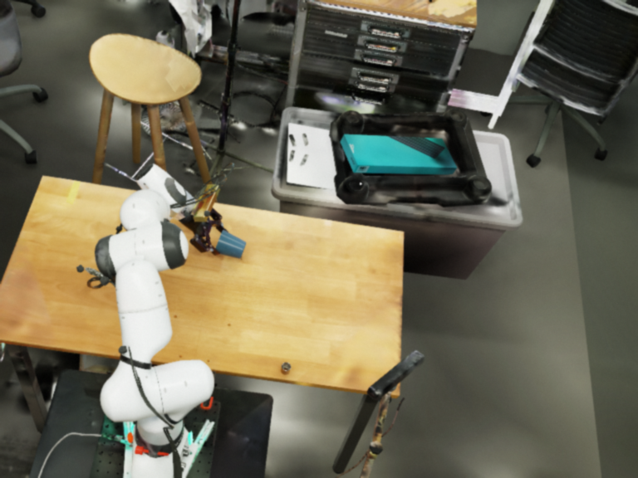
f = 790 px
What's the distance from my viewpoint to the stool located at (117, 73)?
2.83 metres.
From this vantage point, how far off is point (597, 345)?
3.42 metres.
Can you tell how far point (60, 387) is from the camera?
2.18 metres.
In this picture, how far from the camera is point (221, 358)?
2.27 metres.
